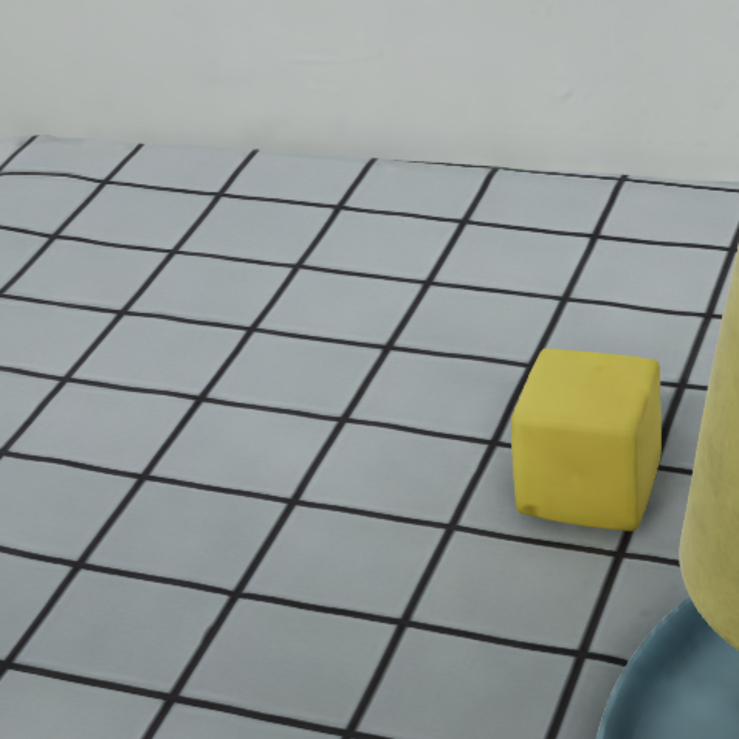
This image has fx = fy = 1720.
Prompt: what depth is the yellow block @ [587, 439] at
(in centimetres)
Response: I'd say 44.5 centimetres.

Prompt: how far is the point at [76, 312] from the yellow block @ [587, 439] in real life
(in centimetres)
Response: Looks like 20.7 centimetres.

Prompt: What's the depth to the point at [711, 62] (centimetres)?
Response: 58.6 centimetres from the camera.

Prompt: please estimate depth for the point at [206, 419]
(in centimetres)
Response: Roughly 52.1 centimetres from the viewpoint.

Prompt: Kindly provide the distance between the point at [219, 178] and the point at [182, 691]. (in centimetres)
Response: I'd say 26.3 centimetres.

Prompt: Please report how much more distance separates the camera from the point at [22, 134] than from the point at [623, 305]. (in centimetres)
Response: Roughly 14.3 centimetres farther from the camera.

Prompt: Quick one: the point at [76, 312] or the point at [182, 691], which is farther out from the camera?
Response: The point at [76, 312] lies farther out.

